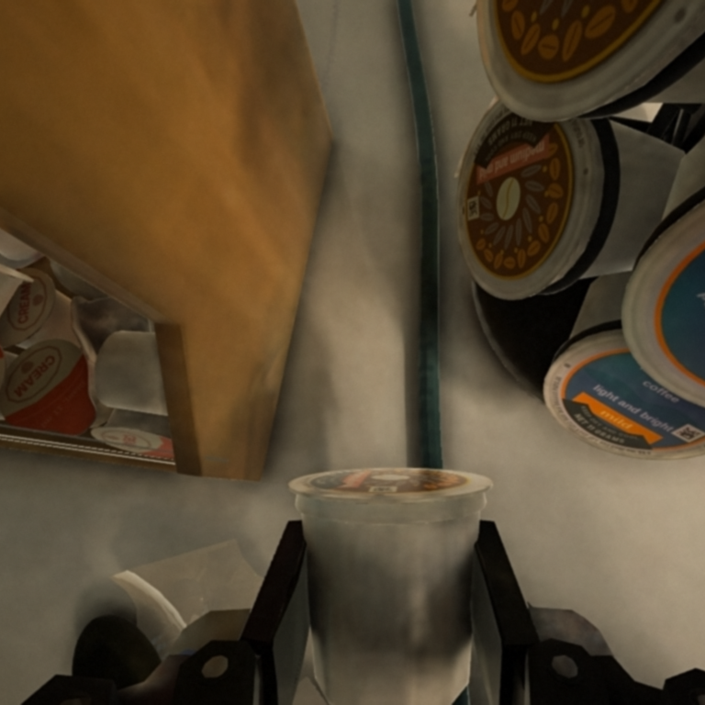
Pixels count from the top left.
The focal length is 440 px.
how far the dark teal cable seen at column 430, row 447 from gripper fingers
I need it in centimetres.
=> Around 5.9 centimeters
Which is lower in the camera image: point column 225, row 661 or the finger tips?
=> Point column 225, row 661
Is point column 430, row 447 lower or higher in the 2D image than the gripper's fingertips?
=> Higher
